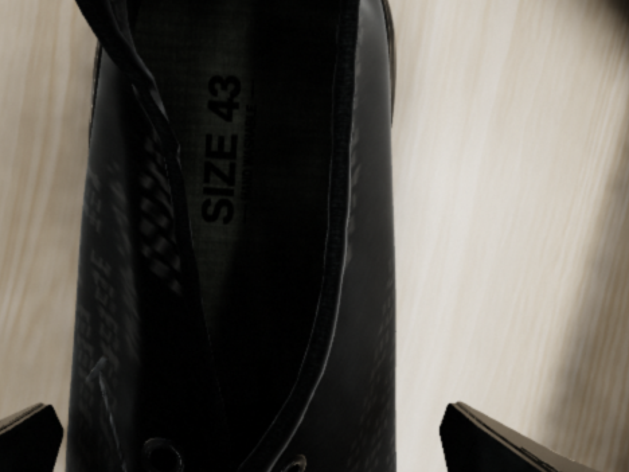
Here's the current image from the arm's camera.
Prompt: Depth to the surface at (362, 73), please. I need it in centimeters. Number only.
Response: 10.3

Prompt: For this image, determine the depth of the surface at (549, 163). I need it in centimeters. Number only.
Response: 19.0

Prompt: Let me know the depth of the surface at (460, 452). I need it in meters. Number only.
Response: 0.117

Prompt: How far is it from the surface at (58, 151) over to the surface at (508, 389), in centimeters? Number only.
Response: 16.9

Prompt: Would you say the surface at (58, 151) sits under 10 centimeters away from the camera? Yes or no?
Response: no

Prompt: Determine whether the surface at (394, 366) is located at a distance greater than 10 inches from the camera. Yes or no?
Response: no

